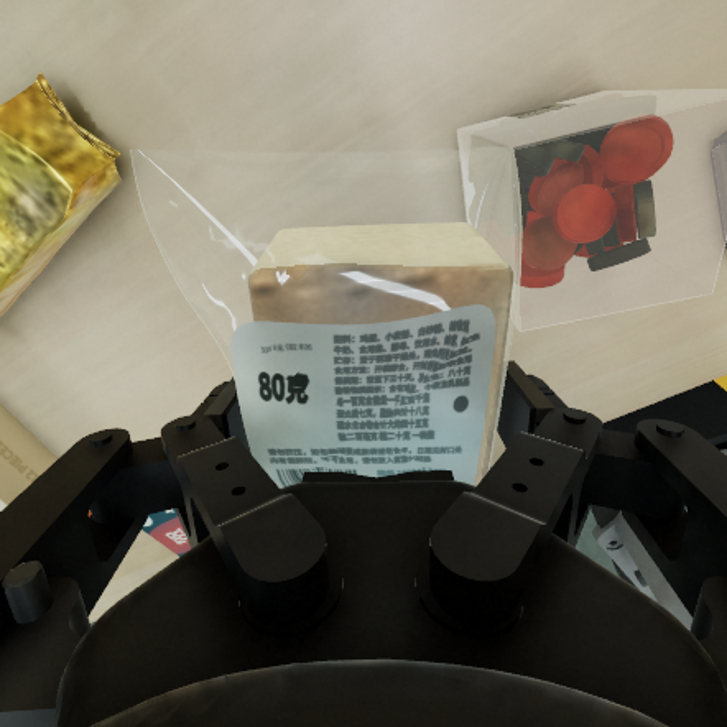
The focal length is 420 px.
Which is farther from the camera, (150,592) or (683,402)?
(683,402)

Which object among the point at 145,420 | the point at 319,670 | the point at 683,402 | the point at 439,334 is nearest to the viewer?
the point at 319,670

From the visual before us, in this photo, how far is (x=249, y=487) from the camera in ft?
0.25

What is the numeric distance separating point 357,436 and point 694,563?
0.07 metres

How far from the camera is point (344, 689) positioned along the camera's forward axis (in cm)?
2.7

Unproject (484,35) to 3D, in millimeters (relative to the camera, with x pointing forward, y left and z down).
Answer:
(209, -64, -176)

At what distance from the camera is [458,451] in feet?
0.41

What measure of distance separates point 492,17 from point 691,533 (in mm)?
245

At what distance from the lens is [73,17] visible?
7.93 inches

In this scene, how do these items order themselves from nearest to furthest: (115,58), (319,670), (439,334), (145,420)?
(319,670) → (439,334) → (115,58) → (145,420)

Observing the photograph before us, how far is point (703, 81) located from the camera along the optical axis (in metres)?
0.22

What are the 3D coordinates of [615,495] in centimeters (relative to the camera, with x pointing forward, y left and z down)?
(10.1, -5.8, 2.9)

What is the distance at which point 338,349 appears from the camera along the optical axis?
0.344 ft

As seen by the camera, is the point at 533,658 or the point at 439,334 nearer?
the point at 533,658

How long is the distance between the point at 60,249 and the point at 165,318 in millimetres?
79

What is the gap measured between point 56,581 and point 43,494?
0.060 ft

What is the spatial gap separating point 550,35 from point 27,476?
0.48m

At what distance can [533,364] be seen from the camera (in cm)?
32.9

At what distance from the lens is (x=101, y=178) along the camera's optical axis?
22.9 cm

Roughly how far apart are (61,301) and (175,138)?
0.15 meters

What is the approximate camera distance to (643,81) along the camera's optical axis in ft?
0.73

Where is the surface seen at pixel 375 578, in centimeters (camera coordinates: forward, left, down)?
(6.5, -0.2, 3.1)

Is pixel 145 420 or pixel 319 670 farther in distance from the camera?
pixel 145 420
